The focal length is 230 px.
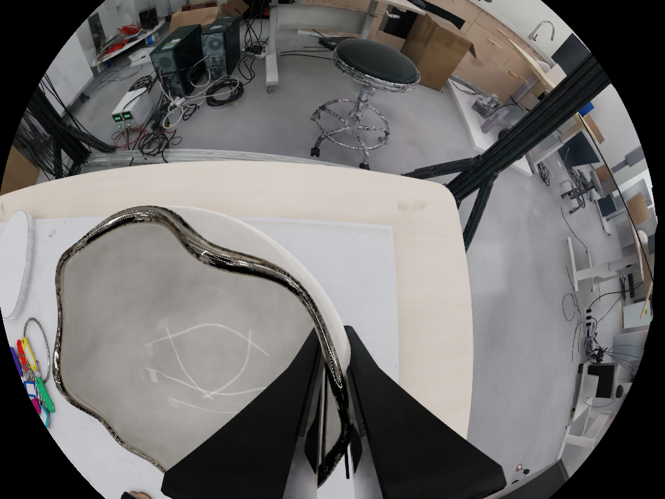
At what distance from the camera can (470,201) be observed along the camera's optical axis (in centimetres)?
112.6

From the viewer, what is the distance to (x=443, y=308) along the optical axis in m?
0.236

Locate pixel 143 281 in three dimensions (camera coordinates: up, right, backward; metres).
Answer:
(-0.018, -0.106, -0.099)

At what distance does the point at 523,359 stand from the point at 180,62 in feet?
8.193

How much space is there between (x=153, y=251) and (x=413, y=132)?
1.406 m

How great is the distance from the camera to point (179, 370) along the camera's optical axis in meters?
0.111

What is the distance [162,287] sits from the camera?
11.0cm

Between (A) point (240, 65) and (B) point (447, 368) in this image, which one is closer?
(B) point (447, 368)

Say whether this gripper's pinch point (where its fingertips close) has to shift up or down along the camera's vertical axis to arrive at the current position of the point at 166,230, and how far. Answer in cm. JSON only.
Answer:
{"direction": "up", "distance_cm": 4.6}

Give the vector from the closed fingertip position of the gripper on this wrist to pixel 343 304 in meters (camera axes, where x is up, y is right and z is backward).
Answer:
(-0.009, 0.010, -0.100)

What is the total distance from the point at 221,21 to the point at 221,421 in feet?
5.535

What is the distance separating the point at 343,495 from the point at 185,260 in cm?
25.7

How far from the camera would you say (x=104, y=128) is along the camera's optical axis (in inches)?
31.57

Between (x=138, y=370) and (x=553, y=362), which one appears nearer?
(x=138, y=370)

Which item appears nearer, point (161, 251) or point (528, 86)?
point (161, 251)

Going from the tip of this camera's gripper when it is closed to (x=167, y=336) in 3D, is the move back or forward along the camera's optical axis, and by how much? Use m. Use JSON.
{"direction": "forward", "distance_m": 0.019}

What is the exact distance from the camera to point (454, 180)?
98.6cm

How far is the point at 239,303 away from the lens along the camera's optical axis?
5.13 inches

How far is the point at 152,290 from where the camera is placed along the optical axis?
10.6cm

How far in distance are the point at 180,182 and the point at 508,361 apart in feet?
4.902

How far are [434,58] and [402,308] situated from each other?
1812 millimetres

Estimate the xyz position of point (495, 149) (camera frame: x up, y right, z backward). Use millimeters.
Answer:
(395, 641, -700)

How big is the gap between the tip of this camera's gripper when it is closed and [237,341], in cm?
7.1

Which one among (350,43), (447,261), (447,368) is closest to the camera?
(447,368)

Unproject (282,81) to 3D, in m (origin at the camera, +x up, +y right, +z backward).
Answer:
(1.001, -0.300, -1.114)

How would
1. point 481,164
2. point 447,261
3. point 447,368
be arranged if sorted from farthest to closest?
point 481,164
point 447,261
point 447,368

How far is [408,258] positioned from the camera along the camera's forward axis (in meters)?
0.243
